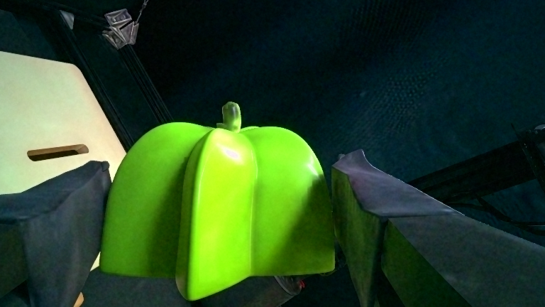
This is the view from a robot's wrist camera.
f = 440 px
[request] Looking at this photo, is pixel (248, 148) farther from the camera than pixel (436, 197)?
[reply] no
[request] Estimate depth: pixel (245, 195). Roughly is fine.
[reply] 8 centimeters
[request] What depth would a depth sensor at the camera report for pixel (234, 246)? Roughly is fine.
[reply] 8 centimeters
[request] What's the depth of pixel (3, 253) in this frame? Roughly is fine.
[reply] 6 centimeters
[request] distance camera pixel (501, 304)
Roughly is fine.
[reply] 4 centimeters
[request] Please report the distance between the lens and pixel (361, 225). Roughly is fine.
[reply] 7 centimeters
